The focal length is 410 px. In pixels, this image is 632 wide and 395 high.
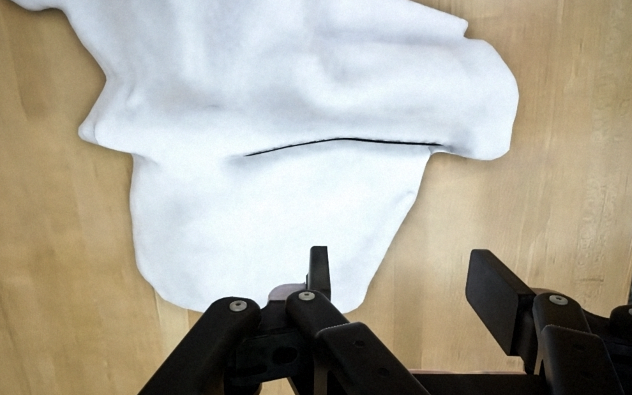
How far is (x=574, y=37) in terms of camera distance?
1.016ft

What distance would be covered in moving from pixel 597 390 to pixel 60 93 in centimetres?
36.6

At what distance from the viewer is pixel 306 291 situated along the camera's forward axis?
116mm

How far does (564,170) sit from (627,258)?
0.103 m

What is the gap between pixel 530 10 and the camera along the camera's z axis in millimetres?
304

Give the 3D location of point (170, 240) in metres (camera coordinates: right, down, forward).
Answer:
(-0.109, 0.032, 0.307)

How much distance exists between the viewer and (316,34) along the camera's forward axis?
0.859ft

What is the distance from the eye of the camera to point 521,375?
9.0cm

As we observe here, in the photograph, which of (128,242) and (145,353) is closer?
(128,242)

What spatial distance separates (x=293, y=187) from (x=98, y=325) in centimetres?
22.4

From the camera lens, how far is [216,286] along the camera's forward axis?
0.305 metres

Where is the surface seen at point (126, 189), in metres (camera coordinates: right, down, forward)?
(-0.156, -0.007, 0.338)

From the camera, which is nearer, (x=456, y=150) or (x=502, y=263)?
(x=502, y=263)

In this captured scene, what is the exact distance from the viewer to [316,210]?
318 mm

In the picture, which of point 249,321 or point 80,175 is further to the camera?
point 80,175

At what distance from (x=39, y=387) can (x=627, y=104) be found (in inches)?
22.44

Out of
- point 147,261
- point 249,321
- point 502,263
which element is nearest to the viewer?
point 249,321

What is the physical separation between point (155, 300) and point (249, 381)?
288mm

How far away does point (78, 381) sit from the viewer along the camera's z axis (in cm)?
38.7

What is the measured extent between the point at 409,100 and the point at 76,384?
15.47 inches

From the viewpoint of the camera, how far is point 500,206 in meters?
0.345

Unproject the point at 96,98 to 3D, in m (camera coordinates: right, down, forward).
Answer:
(-0.170, -0.077, 0.318)

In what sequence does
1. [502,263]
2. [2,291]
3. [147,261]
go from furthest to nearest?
[2,291] → [147,261] → [502,263]
